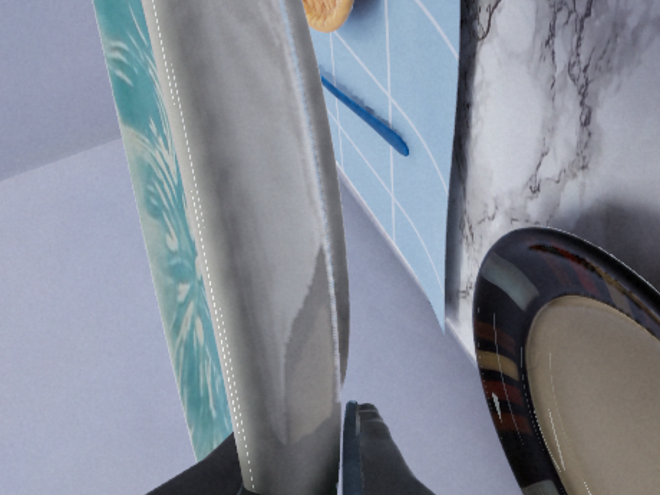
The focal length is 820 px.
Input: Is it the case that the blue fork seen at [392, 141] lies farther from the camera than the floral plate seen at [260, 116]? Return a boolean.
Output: true
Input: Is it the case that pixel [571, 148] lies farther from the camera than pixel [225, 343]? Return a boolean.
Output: true
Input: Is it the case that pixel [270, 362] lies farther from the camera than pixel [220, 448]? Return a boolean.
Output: false
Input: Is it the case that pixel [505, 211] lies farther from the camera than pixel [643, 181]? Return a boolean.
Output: true
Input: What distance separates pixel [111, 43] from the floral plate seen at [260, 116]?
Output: 7.8 inches
